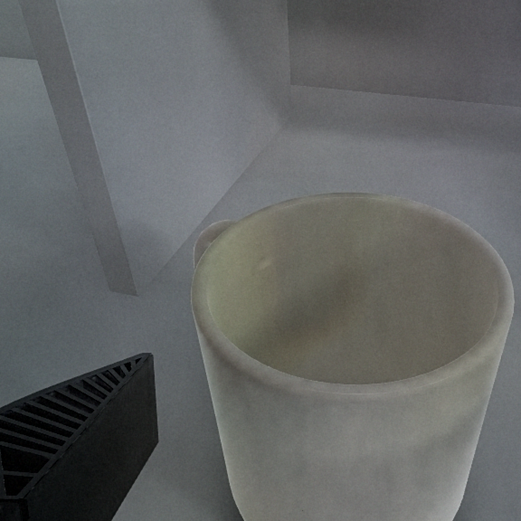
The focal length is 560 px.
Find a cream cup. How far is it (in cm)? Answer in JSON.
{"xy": [364, 380], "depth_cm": 22.4}
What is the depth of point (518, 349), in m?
0.255
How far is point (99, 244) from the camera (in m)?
0.268
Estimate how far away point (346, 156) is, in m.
0.409
